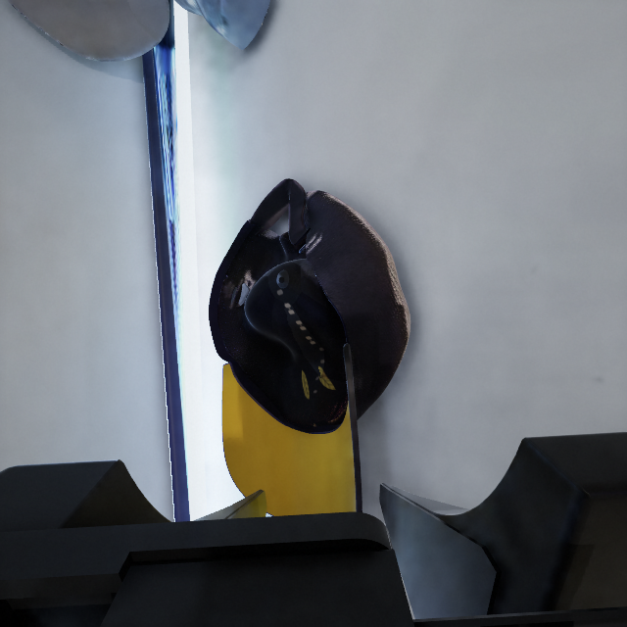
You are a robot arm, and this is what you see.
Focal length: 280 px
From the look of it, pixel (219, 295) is 286 millimetres from the camera.
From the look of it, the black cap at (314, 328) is 208 millimetres from the camera.
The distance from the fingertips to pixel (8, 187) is 381 millimetres.
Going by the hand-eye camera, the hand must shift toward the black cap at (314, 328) up.
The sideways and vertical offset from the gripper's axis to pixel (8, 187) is 288 millimetres to the left and 157 millimetres up.
